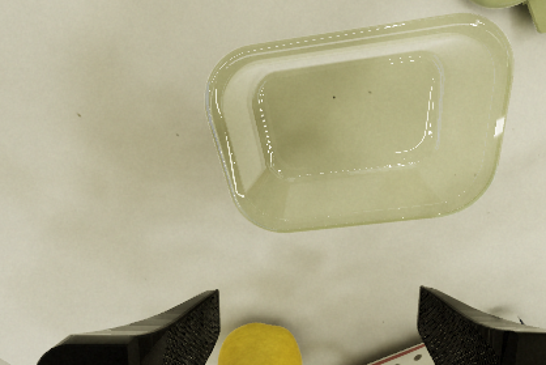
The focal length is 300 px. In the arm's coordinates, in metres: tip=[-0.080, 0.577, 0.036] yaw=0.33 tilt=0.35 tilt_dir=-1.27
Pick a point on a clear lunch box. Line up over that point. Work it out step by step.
Clear lunch box: pixel (405, 106)
Going straight down, the gripper lands at: (320, 216)
Offset right in the picture ≈ 0.052 m
Offset up in the picture ≈ 0.083 m
Picture right, in the arm's axes = (cos(yaw), sin(yaw)) = (cos(0.33), sin(0.33)) = (0.946, 0.324)
Picture up, in the arm's axes = (-sin(yaw), cos(yaw)) = (-0.324, 0.946)
Move = offset right × picture right + offset up × picture up = 0.052 × (0.946, 0.324) + 0.083 × (-0.324, 0.946) = (0.022, 0.095) m
Goal = tip + move = (-0.080, 0.577) + (0.022, 0.095) = (-0.058, 0.672) m
Distance to move = √(0.022² + 0.095²) = 0.098 m
Lined up already (within 0.02 m)? 0.098 ≥ 0.02, so no
